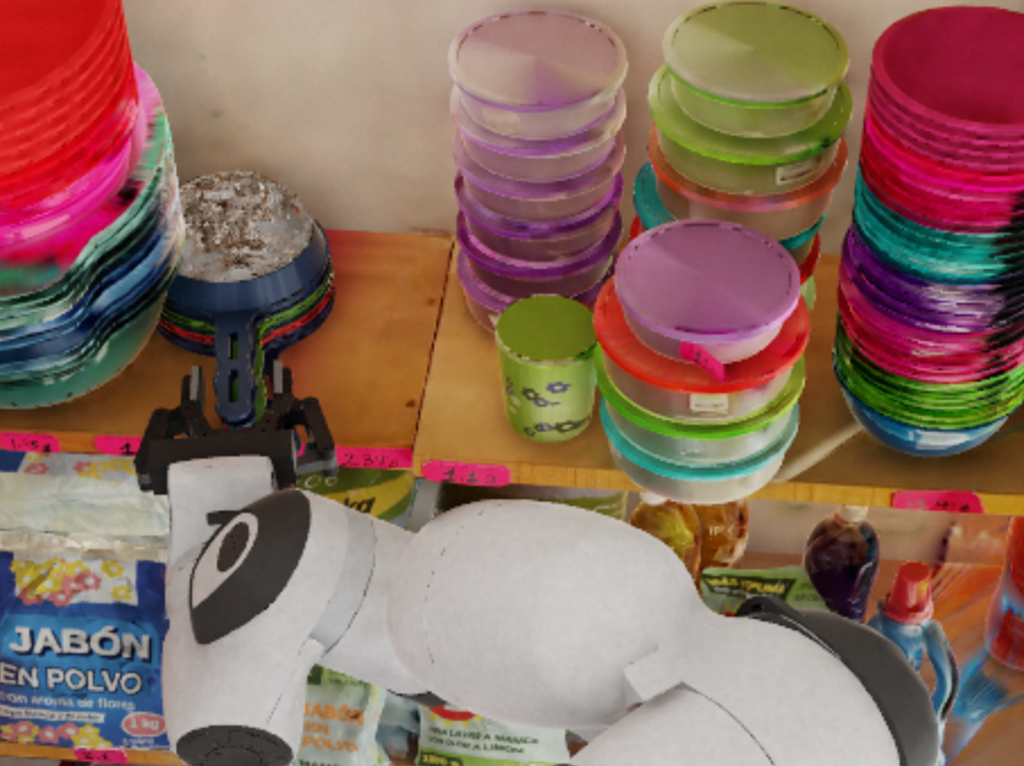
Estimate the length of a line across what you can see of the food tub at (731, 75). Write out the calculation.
Actual span: about 12.8 cm
Opposite edges: (666, 67), (847, 67)
Apparent span = 847 - 666 = 181 px
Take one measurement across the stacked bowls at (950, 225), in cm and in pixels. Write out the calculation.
Actual span: about 32.4 cm
Opposite edges: (901, 451), (999, 7)
Apparent span = sqrt((999 - 901)^2 + (451 - 7)^2) = 455 px
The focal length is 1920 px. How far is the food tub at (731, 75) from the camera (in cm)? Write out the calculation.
Distance = focal length * actual span / apparent span = 1920 * 12.8 / 181 = 135.8 cm
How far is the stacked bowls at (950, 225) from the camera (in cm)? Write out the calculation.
Distance = focal length * actual span / apparent span = 1920 * 32.4 / 455 = 136.7 cm
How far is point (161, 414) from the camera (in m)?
1.338
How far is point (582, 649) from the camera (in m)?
0.850
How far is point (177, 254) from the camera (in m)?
1.410
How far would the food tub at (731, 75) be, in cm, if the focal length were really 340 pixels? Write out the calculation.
Distance = focal length * actual span / apparent span = 340 * 12.8 / 181 = 24.0 cm
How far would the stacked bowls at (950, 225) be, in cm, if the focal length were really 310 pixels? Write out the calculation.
Distance = focal length * actual span / apparent span = 310 * 32.4 / 455 = 22.1 cm
